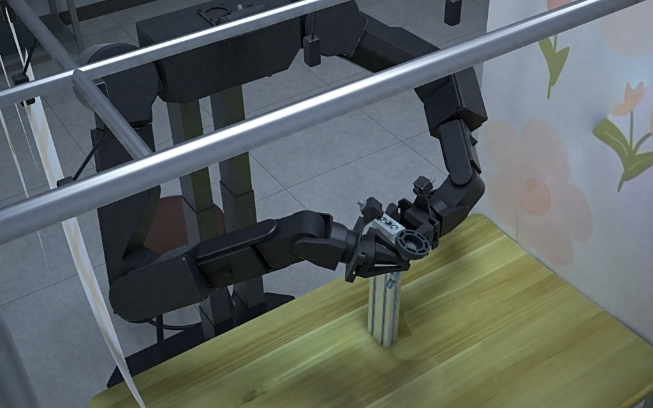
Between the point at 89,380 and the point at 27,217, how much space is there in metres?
2.23

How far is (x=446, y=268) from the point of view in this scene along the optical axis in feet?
5.98

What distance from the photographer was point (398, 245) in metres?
1.29

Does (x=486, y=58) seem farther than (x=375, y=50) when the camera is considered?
No

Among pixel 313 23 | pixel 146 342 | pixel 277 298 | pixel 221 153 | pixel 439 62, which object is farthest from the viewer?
pixel 146 342

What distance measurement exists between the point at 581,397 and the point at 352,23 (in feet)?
2.75

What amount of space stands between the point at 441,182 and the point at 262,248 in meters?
2.07

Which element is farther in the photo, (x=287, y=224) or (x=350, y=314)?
(x=350, y=314)

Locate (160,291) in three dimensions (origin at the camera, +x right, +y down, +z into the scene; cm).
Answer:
(-27.7, 14.6, 132.6)

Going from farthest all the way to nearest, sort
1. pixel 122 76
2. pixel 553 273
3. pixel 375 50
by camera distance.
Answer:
pixel 553 273 → pixel 375 50 → pixel 122 76

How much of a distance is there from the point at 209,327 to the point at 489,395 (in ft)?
2.35

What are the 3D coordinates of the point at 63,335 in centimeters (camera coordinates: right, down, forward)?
(-88.6, 44.1, 267.4)

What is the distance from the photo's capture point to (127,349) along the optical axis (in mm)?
2618

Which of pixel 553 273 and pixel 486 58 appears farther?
pixel 553 273

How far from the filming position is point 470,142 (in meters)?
1.60

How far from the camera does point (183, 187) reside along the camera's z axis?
1689mm

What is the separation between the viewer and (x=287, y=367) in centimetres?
160.9

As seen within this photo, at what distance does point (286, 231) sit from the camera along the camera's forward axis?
129.0cm

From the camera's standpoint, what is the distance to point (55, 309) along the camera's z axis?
108.94 inches

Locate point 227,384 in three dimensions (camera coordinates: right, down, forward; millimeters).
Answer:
(-197, 358, 1580)

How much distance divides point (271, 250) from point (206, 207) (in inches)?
16.69

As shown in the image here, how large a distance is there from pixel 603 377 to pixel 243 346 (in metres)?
0.73

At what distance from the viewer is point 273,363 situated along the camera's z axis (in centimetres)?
161.9
